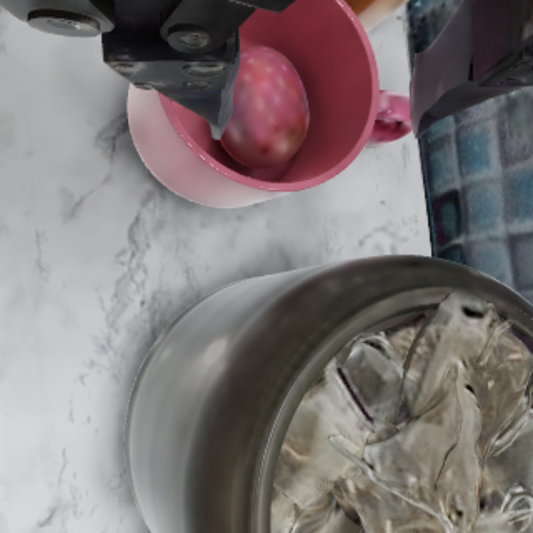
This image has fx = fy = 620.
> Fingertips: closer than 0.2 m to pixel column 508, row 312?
yes
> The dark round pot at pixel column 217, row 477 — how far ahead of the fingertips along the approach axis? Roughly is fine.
0.01 m
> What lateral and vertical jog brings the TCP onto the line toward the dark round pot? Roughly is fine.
left: 0.03 m, down: 0.11 m
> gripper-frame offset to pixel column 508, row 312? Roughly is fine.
right: 0.07 m, down: 0.06 m, forward: 0.03 m
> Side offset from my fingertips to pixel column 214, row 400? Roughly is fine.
left: 0.03 m
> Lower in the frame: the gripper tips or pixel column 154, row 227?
pixel column 154, row 227
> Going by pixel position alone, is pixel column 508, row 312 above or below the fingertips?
below
